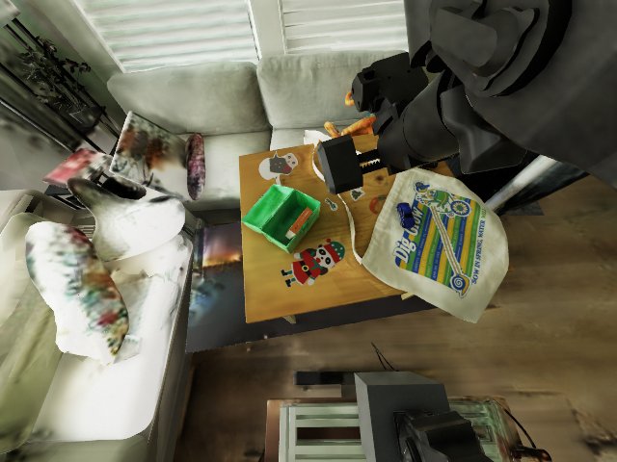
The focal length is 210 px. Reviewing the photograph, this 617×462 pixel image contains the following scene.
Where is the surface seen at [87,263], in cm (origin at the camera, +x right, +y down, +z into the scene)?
(-96.0, 14.0, 93.0)

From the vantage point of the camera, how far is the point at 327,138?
0.670 metres

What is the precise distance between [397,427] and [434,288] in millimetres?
262

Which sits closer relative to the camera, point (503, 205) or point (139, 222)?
point (503, 205)

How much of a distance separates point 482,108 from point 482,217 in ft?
1.822

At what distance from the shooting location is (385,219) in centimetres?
54.0

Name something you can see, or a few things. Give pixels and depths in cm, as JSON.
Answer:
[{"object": "flowered pillow", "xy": [98, 332], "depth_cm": 87.3}, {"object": "tote bag", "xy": [474, 247], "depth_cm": 49.8}, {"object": "patterned cushion", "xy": [139, 147], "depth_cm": 109.8}, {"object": "white pillow", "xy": [149, 231], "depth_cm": 105.4}]

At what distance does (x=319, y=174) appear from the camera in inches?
24.29

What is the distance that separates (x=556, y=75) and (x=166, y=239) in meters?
1.337

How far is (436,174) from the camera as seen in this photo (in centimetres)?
59.4

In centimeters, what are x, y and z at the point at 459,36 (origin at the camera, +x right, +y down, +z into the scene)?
(6.7, -8.6, 9.5)

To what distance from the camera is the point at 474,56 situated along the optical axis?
89mm

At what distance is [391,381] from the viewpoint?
424 mm

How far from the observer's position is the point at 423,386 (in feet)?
1.288

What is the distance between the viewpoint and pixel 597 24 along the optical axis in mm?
63

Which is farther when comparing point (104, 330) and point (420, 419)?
point (104, 330)

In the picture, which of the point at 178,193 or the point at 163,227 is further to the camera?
the point at 178,193

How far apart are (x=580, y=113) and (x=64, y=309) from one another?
1355 mm
